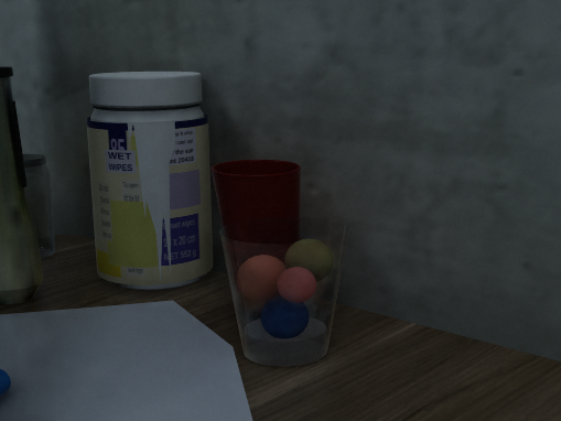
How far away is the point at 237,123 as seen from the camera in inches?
29.96

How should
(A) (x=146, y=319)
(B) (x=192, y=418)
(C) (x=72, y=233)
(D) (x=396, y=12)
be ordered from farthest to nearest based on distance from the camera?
(C) (x=72, y=233), (A) (x=146, y=319), (D) (x=396, y=12), (B) (x=192, y=418)

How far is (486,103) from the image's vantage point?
58.0 centimetres

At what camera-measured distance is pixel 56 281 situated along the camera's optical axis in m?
0.781

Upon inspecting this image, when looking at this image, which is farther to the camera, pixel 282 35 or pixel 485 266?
pixel 282 35

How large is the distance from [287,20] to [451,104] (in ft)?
0.597

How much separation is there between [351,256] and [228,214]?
12.2 centimetres

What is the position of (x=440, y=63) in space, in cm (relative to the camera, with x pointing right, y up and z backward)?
(12.4, 11.4, -60.0)

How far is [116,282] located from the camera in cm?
75.3

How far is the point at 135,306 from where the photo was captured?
0.700 m

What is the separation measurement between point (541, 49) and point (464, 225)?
0.482 feet

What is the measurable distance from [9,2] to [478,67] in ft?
2.205

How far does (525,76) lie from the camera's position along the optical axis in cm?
55.6

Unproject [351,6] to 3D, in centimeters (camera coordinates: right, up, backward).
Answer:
(5.9, 17.1, -64.8)

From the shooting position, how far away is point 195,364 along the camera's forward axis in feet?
1.890

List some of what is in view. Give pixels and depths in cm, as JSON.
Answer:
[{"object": "white tub", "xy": [161, 252], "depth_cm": 74.0}, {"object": "clear cup", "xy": [292, 291], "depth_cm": 54.9}]

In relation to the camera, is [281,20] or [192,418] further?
[281,20]

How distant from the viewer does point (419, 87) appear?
0.617 meters
